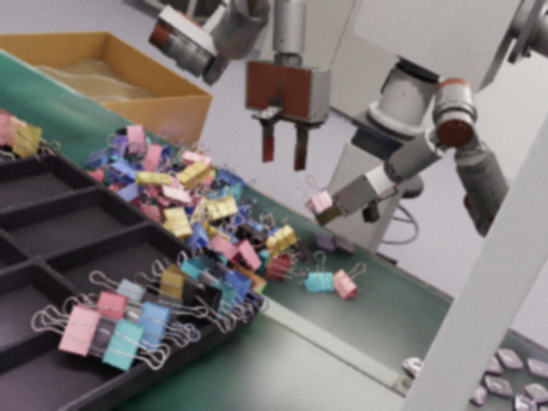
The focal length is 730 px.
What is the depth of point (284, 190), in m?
3.31
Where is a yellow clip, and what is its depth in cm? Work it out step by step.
Pixel: (141, 180)
Endpoints: (135, 177), (166, 174)
Span in the image = √((166 − 135)² + (177 − 174)²) = 31 px
Actual span ≈ 5.1 cm
Depth = focal length × actual span ÷ span in the image = 730 × 5.1 ÷ 31 = 120.1 cm
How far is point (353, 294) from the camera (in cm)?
130.1
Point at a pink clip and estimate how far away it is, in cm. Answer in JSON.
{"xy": [251, 256], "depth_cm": 122.6}
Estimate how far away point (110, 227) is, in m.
1.16
